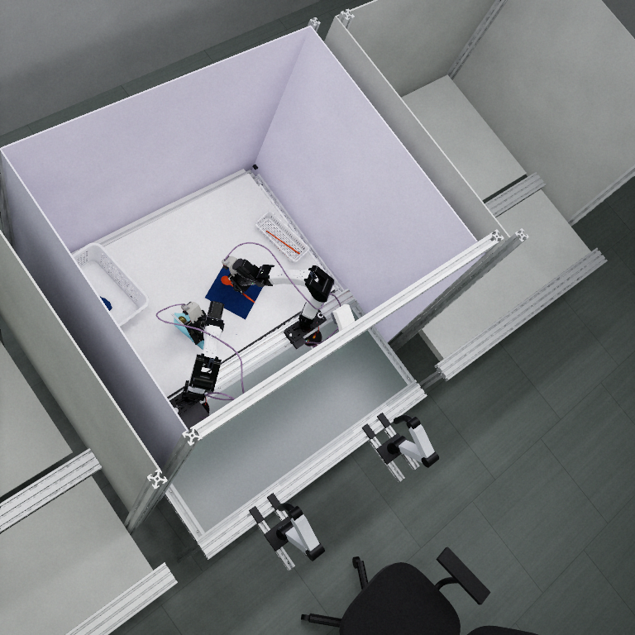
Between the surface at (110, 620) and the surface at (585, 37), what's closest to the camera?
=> surface at (110, 620)
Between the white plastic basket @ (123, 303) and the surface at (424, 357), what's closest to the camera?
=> white plastic basket @ (123, 303)
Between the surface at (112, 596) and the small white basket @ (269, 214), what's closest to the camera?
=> surface at (112, 596)
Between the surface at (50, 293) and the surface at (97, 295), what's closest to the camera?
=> surface at (97, 295)
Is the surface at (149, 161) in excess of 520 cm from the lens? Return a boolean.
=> false
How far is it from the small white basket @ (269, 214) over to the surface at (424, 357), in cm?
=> 139
